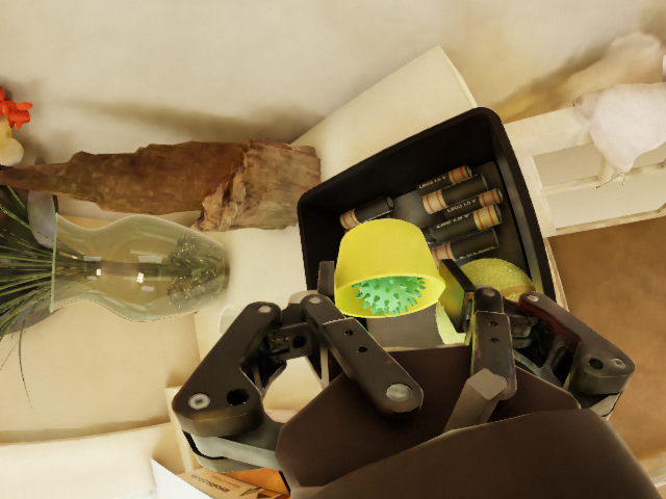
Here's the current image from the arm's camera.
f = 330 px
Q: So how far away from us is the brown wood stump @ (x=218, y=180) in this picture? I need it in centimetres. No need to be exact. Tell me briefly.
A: The depth at the brown wood stump @ (x=218, y=180) is 30 centimetres.
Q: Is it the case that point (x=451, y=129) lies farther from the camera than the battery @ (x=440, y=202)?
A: No.
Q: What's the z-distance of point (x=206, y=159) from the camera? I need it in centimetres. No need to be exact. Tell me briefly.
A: Measured from the camera, point (x=206, y=159) is 28 centimetres away.
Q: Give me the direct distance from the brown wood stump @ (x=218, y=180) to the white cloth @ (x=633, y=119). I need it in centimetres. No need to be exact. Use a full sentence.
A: From the brown wood stump @ (x=218, y=180) to the white cloth @ (x=633, y=119) it is 41 centimetres.
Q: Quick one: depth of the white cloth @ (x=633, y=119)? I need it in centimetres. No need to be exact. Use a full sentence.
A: In camera coordinates, the white cloth @ (x=633, y=119) has a depth of 22 centimetres.
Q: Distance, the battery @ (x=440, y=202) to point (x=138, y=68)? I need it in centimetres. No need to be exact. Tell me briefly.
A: From the battery @ (x=440, y=202) to point (x=138, y=68) it is 26 centimetres.
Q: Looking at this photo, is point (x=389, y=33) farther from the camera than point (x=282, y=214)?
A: No.
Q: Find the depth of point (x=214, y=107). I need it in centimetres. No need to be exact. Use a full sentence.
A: Seen from the camera, point (x=214, y=107) lies at a depth of 28 centimetres.
